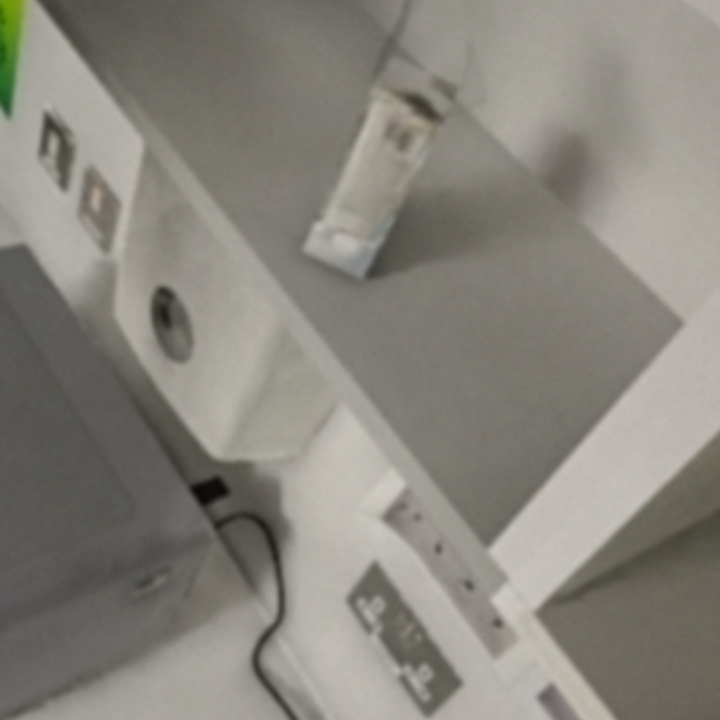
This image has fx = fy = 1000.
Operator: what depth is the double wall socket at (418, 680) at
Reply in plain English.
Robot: Looking through the camera, the double wall socket at (418, 680) is about 1003 mm away.
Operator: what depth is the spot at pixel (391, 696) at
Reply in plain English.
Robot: Looking through the camera, the spot at pixel (391, 696) is about 1049 mm away.
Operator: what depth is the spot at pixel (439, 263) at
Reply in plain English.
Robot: Looking through the camera, the spot at pixel (439, 263) is about 643 mm away.
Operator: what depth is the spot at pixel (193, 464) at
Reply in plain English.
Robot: Looking through the camera, the spot at pixel (193, 464) is about 1255 mm away.
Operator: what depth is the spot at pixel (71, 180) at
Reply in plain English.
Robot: Looking through the camera, the spot at pixel (71, 180) is about 1324 mm away.
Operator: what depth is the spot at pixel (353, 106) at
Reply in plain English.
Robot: Looking through the camera, the spot at pixel (353, 106) is about 733 mm away.
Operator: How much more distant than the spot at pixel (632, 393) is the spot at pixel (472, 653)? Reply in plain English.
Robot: Relative to the spot at pixel (632, 393), the spot at pixel (472, 653) is further back by 520 mm.
